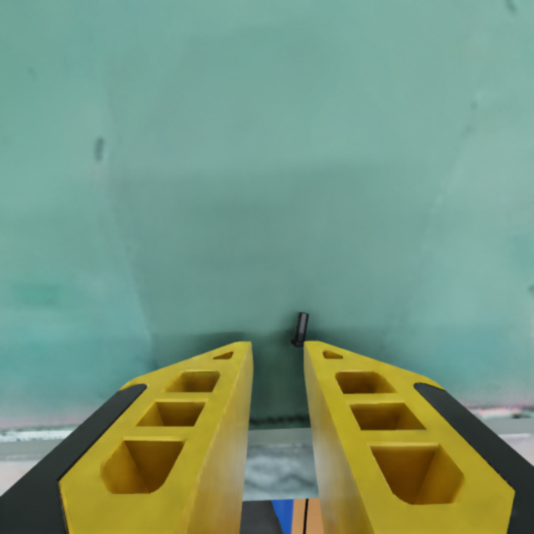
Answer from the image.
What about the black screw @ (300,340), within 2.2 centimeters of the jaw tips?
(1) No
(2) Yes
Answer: (2) Yes
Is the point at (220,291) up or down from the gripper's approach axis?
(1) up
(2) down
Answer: (1) up
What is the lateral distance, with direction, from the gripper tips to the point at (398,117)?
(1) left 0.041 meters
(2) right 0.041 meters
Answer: (2) right 0.041 meters
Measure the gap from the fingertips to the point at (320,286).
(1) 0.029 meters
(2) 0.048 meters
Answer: (1) 0.029 meters
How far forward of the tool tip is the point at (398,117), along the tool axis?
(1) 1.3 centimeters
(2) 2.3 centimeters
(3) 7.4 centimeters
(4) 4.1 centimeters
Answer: (4) 4.1 centimeters
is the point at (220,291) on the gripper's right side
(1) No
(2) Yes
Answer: (1) No
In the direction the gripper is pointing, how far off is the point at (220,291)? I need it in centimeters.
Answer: 1.7 centimeters.
